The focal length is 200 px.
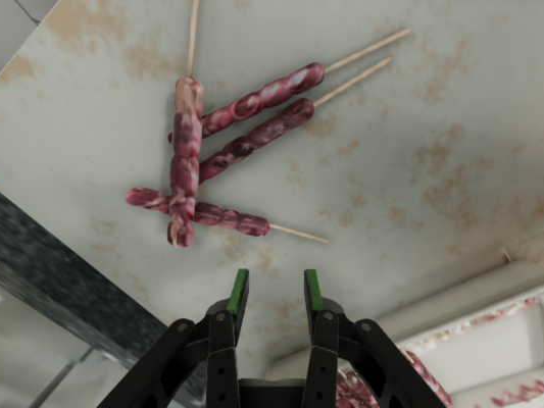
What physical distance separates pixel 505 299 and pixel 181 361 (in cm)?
30.8

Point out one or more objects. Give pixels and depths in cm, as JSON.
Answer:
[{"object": "meat skewer", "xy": [189, 170], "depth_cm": 17.1}]

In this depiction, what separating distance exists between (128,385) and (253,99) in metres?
0.18

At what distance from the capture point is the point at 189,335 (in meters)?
0.10

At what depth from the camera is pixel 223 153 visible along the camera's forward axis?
185mm

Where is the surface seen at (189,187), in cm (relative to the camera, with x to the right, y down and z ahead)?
(-7.1, -1.6, 17.7)

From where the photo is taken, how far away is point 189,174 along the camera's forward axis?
173mm

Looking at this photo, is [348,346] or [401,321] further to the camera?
[401,321]

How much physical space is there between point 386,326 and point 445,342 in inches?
4.75

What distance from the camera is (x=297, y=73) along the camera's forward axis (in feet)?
0.51

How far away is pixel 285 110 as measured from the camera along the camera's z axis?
0.558 feet

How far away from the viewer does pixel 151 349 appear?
97 millimetres

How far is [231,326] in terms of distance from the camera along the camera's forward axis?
4.19 inches

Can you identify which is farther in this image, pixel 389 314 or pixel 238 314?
pixel 389 314

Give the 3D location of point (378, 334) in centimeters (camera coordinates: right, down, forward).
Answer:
(5.3, 6.5, 9.8)

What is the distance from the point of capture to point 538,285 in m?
0.20

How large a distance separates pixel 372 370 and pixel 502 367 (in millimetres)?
417

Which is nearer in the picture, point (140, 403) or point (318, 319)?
point (140, 403)
